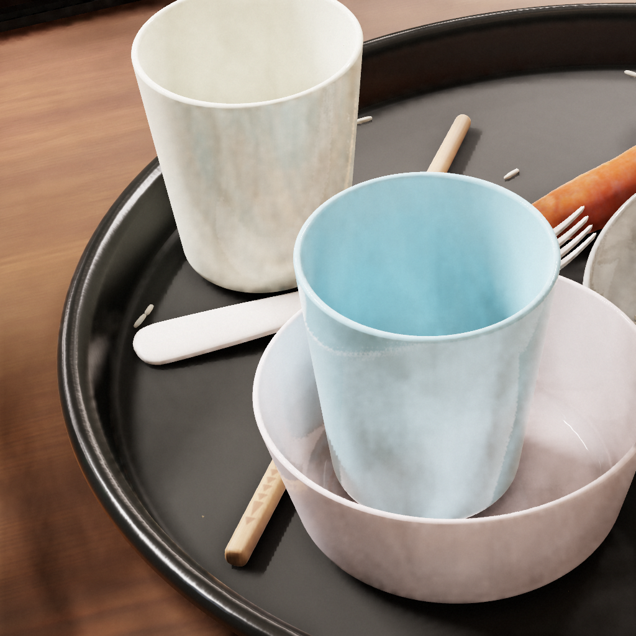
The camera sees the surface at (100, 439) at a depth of 0.721 m.
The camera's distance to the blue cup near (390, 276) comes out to 0.713 m.
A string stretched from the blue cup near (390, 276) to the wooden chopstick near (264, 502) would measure 0.078 m.
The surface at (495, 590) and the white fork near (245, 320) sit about 0.153 m from each other.
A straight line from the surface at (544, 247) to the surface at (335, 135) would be 0.112 m long.
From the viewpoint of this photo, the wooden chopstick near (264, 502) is 0.712 m away.
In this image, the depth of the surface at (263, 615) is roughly 0.656 m.
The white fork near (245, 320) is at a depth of 0.781 m.
